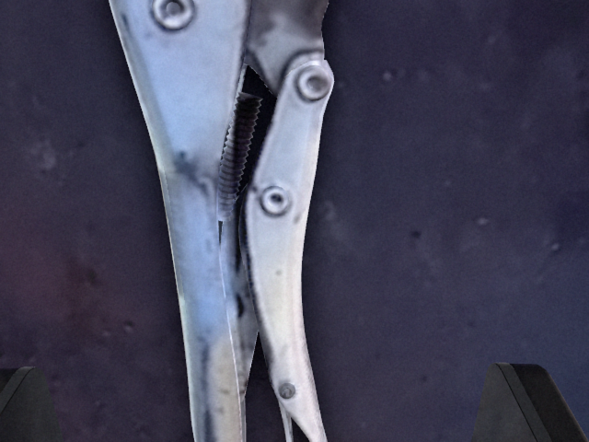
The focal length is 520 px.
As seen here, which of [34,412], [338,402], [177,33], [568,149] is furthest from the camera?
[338,402]

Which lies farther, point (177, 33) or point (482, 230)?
point (482, 230)

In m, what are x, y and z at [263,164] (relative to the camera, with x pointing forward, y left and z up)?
(0.135, 0.008, 0.015)

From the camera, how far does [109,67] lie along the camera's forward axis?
5.63 inches

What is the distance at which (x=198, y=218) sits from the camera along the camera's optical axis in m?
0.137

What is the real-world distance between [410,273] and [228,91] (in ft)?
0.249

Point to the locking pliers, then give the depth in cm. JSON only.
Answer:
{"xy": [218, 273], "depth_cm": 14.1}

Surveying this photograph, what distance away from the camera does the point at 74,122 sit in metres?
0.147

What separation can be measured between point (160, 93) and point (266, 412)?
10.5 centimetres

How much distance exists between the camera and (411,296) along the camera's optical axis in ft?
0.522

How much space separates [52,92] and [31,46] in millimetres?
13

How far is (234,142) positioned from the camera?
0.134 m

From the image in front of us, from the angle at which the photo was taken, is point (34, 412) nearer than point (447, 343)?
Yes

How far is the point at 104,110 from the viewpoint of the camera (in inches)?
5.74

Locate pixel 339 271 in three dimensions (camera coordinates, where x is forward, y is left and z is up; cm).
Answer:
(15.7, -1.4, -1.5)

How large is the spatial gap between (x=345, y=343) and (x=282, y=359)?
0.024 metres

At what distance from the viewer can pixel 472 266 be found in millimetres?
157

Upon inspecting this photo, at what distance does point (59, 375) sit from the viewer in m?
0.166
